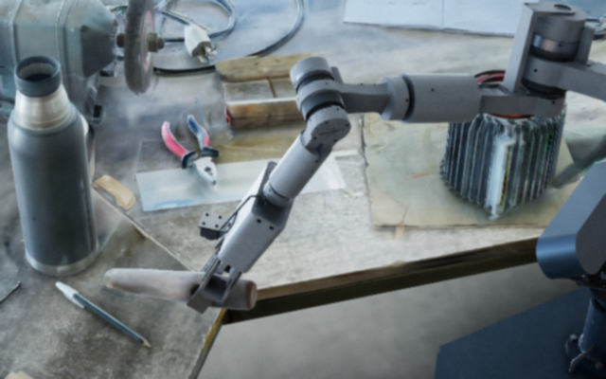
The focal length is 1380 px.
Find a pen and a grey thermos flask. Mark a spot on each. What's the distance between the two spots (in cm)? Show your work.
Pen: at (134, 335), depth ~ 175.0 cm
Grey thermos flask: at (56, 221), depth ~ 177.4 cm
Offset in the image plane ~ 17.8 cm
Depth offset = 177.4 - 175.0 = 2.4 cm
Distance = sqrt(offset in the image plane**2 + depth offset**2) = sqrt(17.8**2 + 2.4**2) = 18.0 cm
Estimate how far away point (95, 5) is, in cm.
205.7
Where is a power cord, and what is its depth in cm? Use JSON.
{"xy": [193, 38], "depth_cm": 220.9}
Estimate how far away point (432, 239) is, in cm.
191.0
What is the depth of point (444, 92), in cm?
156.5
